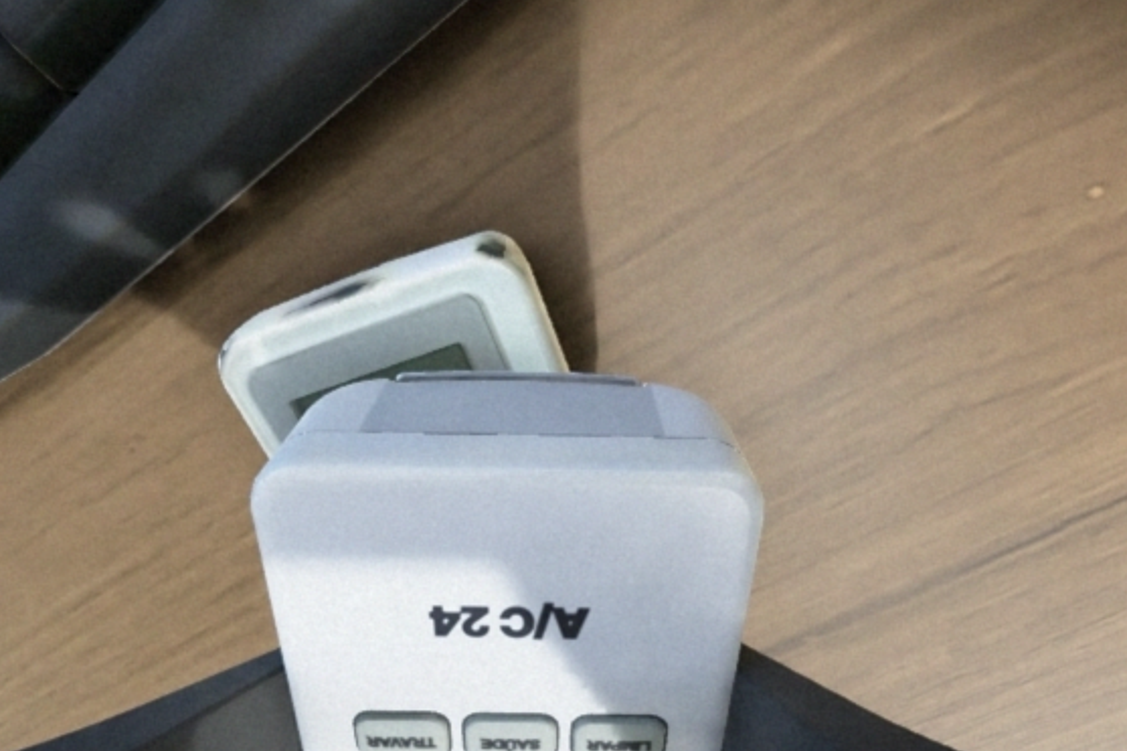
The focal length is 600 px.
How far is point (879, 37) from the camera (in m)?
0.082
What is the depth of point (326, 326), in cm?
7.7
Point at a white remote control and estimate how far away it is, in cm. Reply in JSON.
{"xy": [478, 535], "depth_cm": 5.1}
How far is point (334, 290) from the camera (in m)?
0.079
